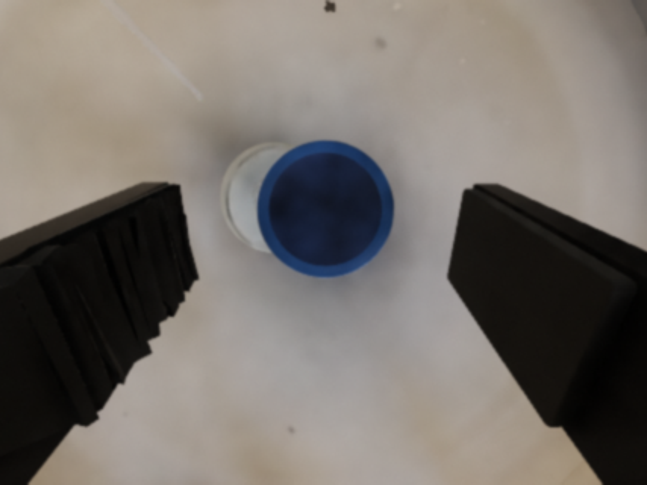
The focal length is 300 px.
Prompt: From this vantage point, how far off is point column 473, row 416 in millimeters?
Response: 174 mm

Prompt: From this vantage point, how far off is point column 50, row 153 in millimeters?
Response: 162 mm

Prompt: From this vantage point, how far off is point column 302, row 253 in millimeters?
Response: 103 mm

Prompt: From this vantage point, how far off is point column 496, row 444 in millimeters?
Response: 170 mm

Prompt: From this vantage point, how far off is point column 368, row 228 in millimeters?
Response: 101 mm

